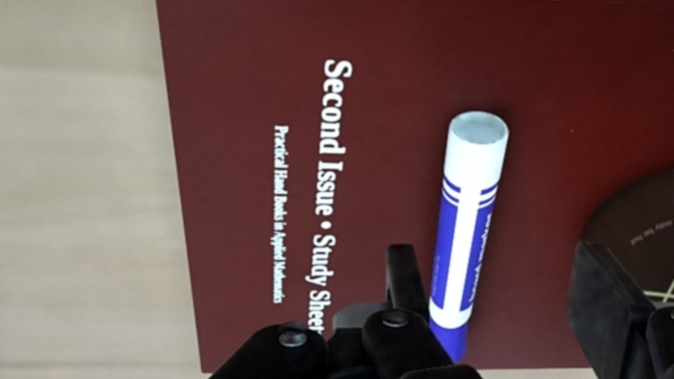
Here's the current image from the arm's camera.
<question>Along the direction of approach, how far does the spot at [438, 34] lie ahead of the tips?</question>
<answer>5.8 centimetres</answer>
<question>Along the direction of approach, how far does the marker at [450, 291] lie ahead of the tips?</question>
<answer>7.8 centimetres</answer>
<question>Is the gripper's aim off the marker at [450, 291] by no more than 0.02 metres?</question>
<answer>No</answer>
